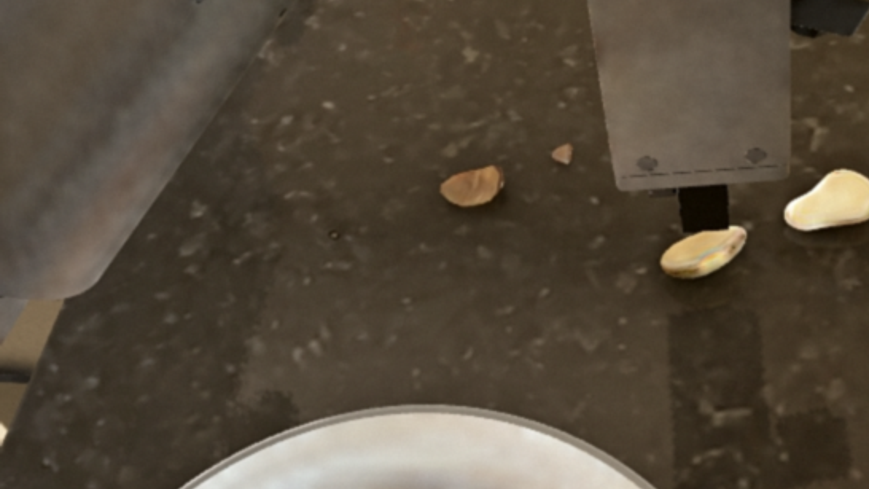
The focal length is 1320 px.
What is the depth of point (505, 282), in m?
0.497
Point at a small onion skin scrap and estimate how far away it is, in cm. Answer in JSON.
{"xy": [492, 177], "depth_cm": 52.7}
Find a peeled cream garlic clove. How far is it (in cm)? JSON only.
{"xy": [680, 255], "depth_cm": 47.6}
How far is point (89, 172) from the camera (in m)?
0.223
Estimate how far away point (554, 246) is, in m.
0.505
